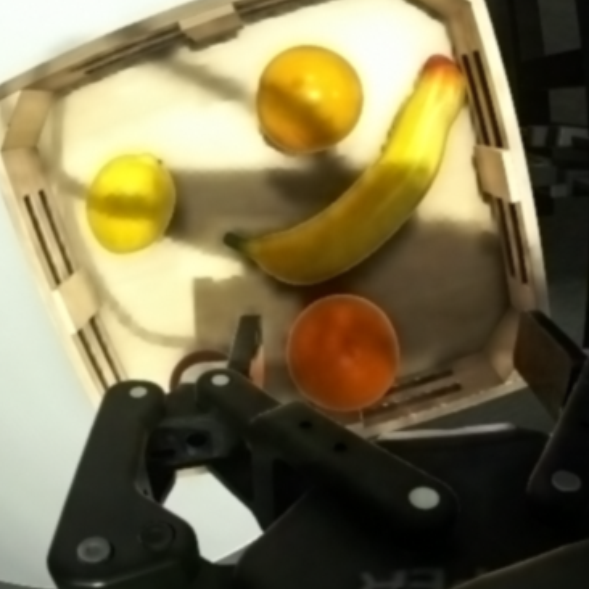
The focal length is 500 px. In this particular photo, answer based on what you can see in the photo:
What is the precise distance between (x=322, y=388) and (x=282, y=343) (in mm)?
69

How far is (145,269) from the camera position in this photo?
1.073ft

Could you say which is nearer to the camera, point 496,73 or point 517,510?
point 517,510

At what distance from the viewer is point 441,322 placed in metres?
0.34

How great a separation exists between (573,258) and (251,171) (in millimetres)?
1071

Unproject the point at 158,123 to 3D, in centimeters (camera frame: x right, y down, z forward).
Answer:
(-8.6, -10.6, 29.3)

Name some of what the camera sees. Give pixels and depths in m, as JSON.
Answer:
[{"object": "yellow banana toy", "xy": [401, 179], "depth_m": 0.274}, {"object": "orange fruit toy", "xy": [322, 361], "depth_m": 0.280}, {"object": "yellow lemon toy", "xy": [124, 218], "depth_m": 0.265}, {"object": "yellow round fruit", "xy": [324, 92], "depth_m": 0.236}]

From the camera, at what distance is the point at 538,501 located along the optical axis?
7.2 cm

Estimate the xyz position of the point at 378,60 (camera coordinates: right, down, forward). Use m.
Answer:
(0.052, -0.142, 0.280)

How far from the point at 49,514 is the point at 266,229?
0.36 metres

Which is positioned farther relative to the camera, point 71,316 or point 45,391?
point 45,391

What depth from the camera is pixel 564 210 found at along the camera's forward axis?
106.1 cm

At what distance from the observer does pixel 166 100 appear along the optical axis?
28.8 centimetres

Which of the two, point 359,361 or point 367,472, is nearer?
point 367,472

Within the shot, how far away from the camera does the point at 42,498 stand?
1.359 feet

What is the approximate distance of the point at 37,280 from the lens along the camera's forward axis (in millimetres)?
280

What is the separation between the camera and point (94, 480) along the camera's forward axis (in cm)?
8.0

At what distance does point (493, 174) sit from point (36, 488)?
46.4 centimetres
